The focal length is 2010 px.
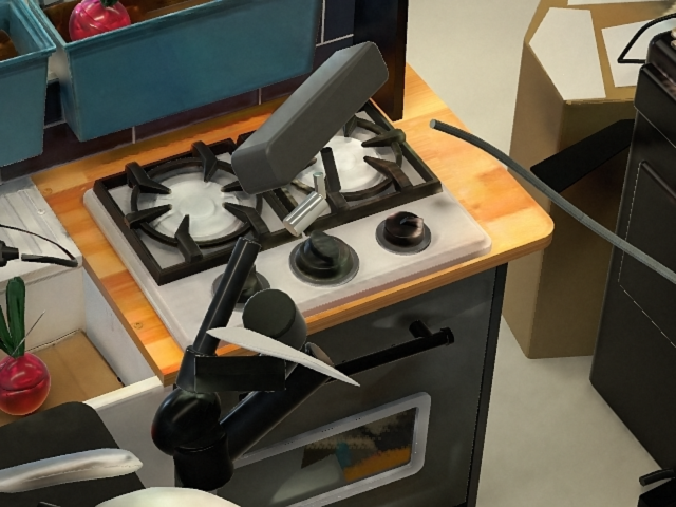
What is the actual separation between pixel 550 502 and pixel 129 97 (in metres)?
0.792

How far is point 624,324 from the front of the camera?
2.286 meters

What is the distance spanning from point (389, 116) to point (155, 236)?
29.3 centimetres

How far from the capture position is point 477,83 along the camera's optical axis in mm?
2848

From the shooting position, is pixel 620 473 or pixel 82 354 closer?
pixel 82 354

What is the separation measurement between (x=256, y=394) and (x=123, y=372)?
0.472m

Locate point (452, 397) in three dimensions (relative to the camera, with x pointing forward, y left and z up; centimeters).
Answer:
(188.6, -10.8, -13.5)

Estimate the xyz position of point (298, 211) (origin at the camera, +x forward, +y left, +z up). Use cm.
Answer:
(130.5, 2.6, 2.7)

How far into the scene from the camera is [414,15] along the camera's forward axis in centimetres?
296.5

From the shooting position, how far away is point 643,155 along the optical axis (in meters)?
2.141

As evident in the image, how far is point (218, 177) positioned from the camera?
1794 mm

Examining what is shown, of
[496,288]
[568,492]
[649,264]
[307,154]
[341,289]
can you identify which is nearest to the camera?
[307,154]

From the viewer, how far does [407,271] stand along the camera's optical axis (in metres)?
1.720

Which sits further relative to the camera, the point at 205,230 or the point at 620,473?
the point at 620,473

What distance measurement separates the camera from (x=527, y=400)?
7.863 feet

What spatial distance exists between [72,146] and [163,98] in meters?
0.098

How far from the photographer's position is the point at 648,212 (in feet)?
7.059

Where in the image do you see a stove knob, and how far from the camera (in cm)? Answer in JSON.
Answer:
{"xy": [332, 264], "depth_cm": 169.6}
